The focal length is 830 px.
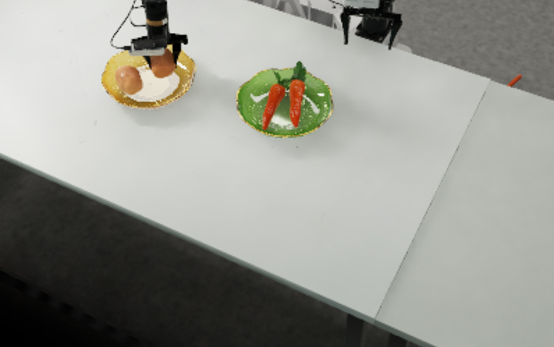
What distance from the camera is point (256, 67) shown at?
2.23 meters

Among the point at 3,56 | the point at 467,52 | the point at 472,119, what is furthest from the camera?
the point at 467,52

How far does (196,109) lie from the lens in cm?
213.4

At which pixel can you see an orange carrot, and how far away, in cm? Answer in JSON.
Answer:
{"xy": [295, 94], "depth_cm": 211.9}

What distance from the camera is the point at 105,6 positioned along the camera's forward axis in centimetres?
240.1

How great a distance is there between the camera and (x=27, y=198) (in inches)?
114.07

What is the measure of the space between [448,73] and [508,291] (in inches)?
26.27

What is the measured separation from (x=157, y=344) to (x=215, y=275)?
0.29 m

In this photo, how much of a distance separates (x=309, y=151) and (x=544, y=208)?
1.849ft

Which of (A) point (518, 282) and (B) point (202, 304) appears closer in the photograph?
(A) point (518, 282)

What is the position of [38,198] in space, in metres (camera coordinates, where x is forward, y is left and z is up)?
(2.897, 0.836, -0.087)

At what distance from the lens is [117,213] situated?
9.368 ft

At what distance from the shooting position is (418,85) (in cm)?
218.8

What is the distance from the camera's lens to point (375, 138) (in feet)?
6.79

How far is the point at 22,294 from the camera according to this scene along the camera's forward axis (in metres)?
2.65

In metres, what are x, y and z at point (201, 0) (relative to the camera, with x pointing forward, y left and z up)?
(2.415, 0.223, 0.508)

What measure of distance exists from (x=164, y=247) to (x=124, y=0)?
0.83m
